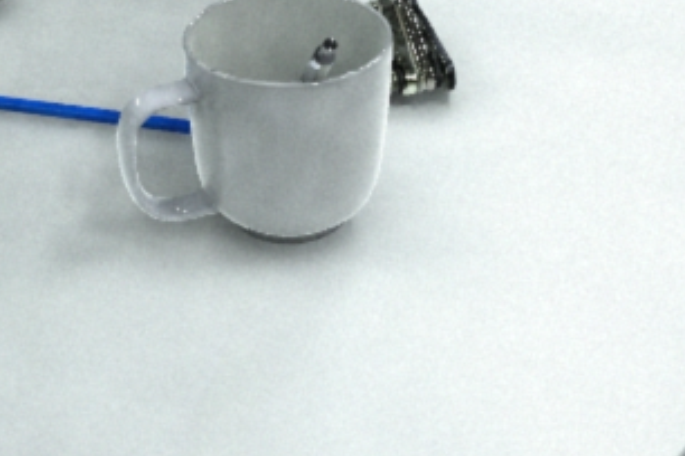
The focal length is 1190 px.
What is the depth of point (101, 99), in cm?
65.7
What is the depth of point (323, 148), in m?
0.503
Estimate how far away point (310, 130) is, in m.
0.496
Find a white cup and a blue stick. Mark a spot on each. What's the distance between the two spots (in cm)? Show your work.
White cup: at (254, 57), depth ≈ 57.0 cm
Blue stick: at (59, 112), depth ≈ 63.6 cm
Offset in the image plane ≈ 11.1 cm
Depth offset = 63.6 − 57.0 = 6.6 cm
Straight-line distance = √(offset in the image plane² + depth offset²) = √(11.1² + 6.6²) = 12.9 cm
